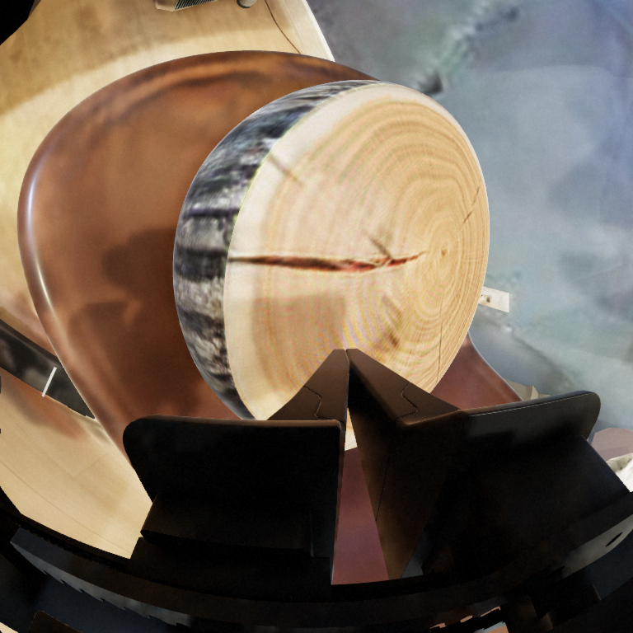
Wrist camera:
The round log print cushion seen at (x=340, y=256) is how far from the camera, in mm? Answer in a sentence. Relative to the camera, the round log print cushion seen at (x=340, y=256) sits at a depth of 201 mm.
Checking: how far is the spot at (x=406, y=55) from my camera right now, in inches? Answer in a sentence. Seen from the camera, the spot at (x=406, y=55) lies at a depth of 20 in.
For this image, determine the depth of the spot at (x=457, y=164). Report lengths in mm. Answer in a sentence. Along the camera's viewing axis, the spot at (x=457, y=164) is 252 mm out.
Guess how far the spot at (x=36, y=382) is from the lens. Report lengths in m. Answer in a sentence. Relative to the camera, the spot at (x=36, y=382) sits at a depth of 0.42 m.
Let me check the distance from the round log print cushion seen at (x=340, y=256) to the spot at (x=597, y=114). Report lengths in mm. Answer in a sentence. Measured point to point, the round log print cushion seen at (x=340, y=256) and the spot at (x=597, y=114) are 582 mm apart.
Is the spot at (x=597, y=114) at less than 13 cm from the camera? No
